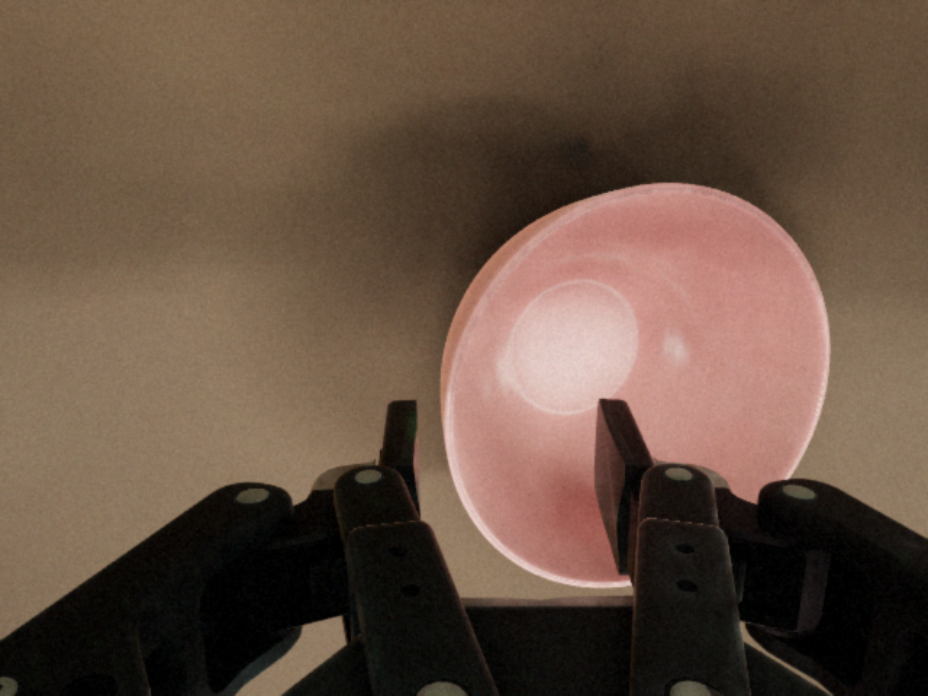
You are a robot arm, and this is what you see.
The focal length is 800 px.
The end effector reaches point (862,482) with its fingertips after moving 15.7 centimeters to the right, 8.1 centimeters down and 13.6 centimeters forward.
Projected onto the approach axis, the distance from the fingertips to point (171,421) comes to 5.7 centimeters.
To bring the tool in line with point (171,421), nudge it left.
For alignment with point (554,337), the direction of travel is right.
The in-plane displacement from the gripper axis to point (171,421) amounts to 9.8 centimeters to the left and 2.0 centimeters down.
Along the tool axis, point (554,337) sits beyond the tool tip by 8.7 centimeters.
